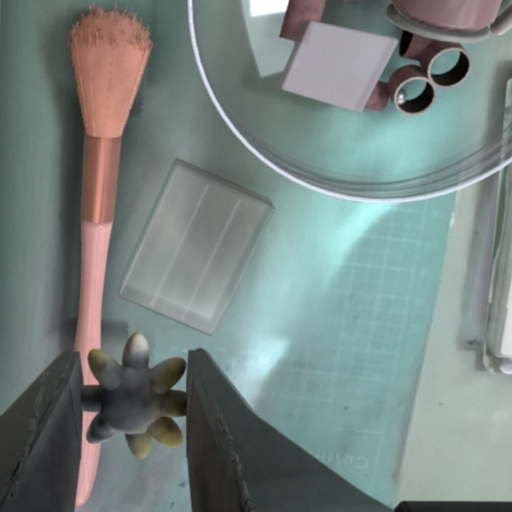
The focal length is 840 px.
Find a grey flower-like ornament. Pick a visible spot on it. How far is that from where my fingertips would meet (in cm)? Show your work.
Where the fingertips would meet: pixel (131, 341), depth ≈ 14.5 cm
Grey flower-like ornament: pixel (132, 384), depth ≈ 14.5 cm
Forward = object depth − fingertip depth = 14.5 − 14.5 = 0.0 cm
Right of the fingertips ≈ 0.0 cm
Down from the fingertips ≈ 0.7 cm
Distance = √(forward² + right² + down²) = √(0.0² + 0.0² + 0.7²) = 0.7 cm
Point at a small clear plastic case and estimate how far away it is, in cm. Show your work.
Position in the image: (183, 231)
Edge pixels: (164, 317), (226, 180)
Size in the image = √((226 − 164)² + (317 − 180)²) = 150 px
Actual size ≈ 5.3 cm
Depth = focal length × actual size ÷ size in the image = 840 × 5.3 ÷ 150 = 29.7 cm
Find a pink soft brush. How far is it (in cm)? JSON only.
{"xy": [104, 88], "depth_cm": 27.3}
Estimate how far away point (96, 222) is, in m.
0.29
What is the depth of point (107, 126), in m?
0.28
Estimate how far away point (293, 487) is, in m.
0.09
